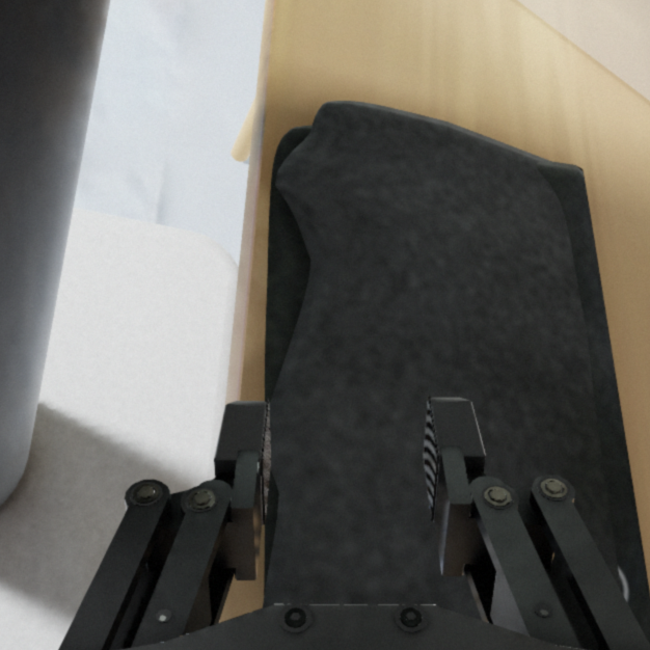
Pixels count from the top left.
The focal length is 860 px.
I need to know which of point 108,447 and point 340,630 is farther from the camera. point 108,447
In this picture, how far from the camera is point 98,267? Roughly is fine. 0.77 meters
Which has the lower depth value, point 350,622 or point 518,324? point 350,622
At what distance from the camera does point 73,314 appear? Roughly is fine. 0.75 meters
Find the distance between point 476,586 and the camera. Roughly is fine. 0.15 meters
